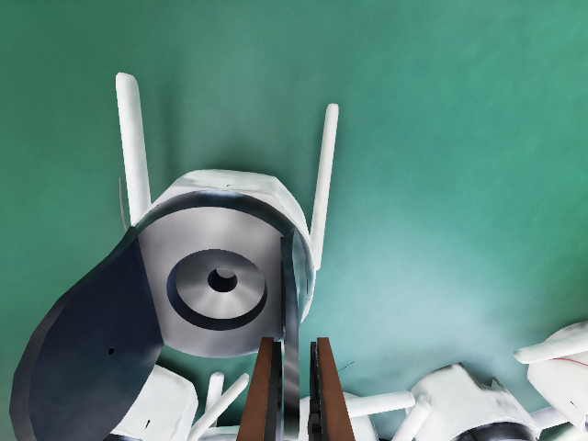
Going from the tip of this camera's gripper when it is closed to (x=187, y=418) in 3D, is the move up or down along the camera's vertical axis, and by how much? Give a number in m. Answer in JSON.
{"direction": "down", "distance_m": 0.147}

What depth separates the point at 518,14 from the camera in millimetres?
164

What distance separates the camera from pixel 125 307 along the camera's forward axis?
104 mm

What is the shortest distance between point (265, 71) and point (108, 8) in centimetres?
10.5

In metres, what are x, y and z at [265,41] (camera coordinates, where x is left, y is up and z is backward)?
(0.020, 0.125, -0.161)

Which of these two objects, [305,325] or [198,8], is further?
[305,325]

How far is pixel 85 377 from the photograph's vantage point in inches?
3.27

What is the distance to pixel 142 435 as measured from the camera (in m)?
0.198

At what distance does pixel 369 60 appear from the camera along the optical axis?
16.9 cm

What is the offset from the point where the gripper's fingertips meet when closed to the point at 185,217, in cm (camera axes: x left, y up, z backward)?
(5.4, 5.8, -2.4)

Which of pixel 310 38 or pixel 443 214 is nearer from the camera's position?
pixel 310 38

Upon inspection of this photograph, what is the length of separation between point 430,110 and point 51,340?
24.9 cm

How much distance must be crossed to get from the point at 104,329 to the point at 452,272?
0.932 ft

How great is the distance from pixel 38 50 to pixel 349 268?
291 mm

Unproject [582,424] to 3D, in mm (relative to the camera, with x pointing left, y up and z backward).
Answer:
(-313, -221, -250)

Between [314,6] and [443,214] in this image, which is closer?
[314,6]

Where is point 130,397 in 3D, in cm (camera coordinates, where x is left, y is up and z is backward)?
(7.5, -8.2, -10.7)

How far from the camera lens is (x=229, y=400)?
0.798 ft

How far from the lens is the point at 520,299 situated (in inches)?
10.24

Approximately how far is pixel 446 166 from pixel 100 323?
25.1 cm

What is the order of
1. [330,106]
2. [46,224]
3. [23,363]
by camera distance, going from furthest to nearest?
[46,224]
[330,106]
[23,363]

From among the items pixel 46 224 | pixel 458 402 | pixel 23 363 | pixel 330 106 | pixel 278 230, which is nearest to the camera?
pixel 23 363

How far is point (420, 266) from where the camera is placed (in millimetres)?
236

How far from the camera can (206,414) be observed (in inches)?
10.02

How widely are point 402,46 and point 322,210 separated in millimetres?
133

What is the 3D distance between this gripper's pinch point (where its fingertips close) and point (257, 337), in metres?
0.062

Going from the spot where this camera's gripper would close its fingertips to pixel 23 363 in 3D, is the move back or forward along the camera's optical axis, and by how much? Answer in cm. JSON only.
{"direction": "back", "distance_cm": 2.3}
